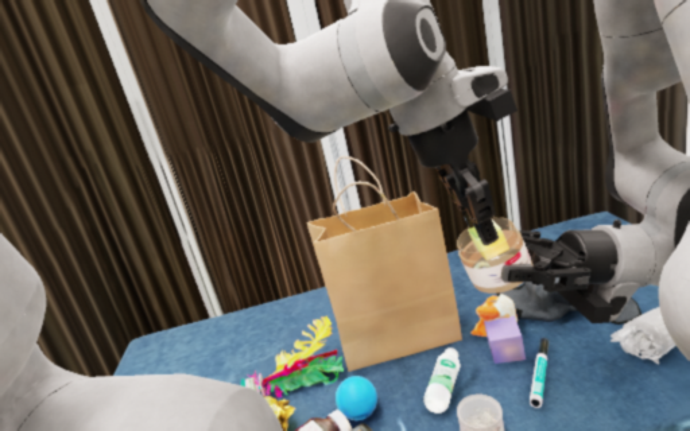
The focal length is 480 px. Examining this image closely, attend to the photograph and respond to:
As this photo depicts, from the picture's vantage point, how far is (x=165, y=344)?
108.1 centimetres

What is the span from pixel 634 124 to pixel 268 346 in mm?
751

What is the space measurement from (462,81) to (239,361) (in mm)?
704

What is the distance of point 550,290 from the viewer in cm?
58.6

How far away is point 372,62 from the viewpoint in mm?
420

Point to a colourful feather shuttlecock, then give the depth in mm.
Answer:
(305, 371), 839 mm

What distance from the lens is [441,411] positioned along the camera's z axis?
0.710 m

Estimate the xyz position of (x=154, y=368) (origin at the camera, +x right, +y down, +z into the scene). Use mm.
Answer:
(-398, 319, 1002)

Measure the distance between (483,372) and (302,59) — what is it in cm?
57.8

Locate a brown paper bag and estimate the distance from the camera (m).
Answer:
(380, 275), 0.795 m

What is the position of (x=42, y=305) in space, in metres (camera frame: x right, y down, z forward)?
(-0.143, 0.042, 0.227)

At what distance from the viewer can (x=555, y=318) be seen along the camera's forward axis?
2.750 ft

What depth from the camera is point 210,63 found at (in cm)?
39.4

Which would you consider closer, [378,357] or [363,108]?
[363,108]

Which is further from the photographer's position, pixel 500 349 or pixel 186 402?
pixel 500 349

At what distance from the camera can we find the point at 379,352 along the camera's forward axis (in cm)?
84.6

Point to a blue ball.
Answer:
[356, 399]

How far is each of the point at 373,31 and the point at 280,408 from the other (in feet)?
1.868

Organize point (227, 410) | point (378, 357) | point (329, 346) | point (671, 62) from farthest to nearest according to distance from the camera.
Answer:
point (329, 346) → point (378, 357) → point (671, 62) → point (227, 410)

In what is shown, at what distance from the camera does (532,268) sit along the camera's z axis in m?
0.603
